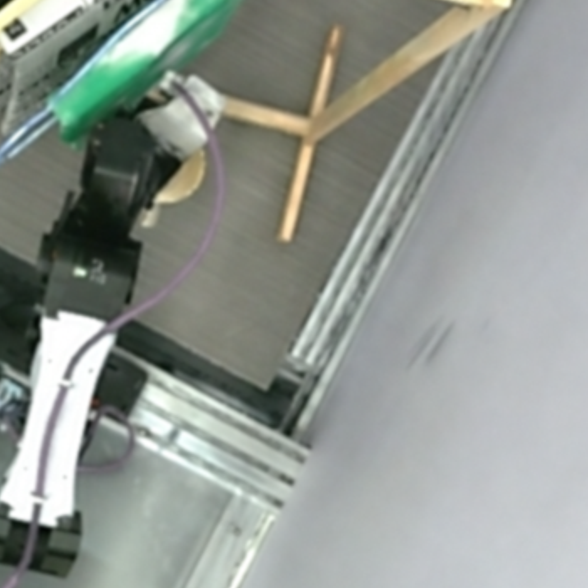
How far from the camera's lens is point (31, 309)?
4.470ft

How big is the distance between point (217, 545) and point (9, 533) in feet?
1.492

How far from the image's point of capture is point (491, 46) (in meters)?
1.558

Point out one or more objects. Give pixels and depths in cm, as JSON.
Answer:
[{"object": "yellow hanger", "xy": [12, 10], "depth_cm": 93.4}]

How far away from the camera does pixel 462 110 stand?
5.067ft

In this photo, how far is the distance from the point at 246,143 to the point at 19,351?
37.1 cm

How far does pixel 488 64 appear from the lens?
1.556m

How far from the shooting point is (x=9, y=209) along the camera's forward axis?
54.29 inches

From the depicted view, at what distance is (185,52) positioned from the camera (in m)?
1.194

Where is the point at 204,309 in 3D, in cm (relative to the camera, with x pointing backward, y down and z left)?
(-142.1, 1.9, 10.8)

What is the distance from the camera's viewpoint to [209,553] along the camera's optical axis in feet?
4.597

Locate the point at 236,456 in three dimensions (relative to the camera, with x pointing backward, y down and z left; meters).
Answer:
(-1.424, 0.195, 0.070)

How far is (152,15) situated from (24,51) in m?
0.122

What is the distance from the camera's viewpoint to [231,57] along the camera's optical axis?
1.449m
